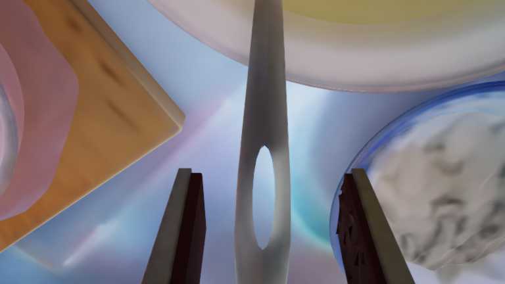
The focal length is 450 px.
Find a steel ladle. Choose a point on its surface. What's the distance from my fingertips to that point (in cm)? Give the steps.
Where the fingertips would meet: at (270, 201), depth ~ 12.8 cm
Steel ladle: at (273, 260), depth ~ 12.0 cm
Ahead = object depth - fingertip depth = 12.0 - 12.8 = -0.8 cm
Right of the fingertips ~ 0.1 cm
Down from the fingertips ~ 1.5 cm
Straight-line distance = sqrt(ahead**2 + right**2 + down**2) = sqrt((-0.8)**2 + 0.1**2 + 1.5**2) = 1.7 cm
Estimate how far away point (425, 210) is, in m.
0.281
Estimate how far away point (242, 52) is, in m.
0.154
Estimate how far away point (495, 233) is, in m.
0.285
